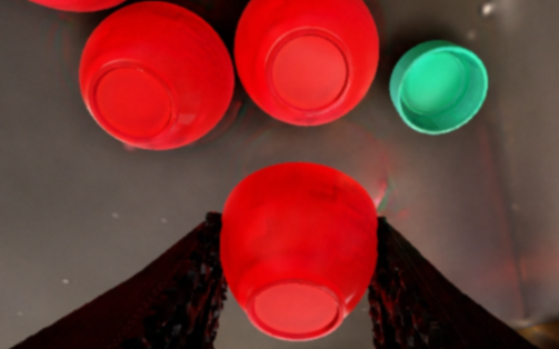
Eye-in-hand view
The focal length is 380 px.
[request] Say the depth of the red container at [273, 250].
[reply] roughly 3.1 in
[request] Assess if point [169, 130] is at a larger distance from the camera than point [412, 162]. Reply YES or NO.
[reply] NO
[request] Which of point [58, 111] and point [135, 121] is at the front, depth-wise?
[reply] point [135, 121]
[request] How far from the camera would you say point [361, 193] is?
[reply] roughly 3.6 in
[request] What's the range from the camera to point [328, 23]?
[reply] roughly 3.3 in
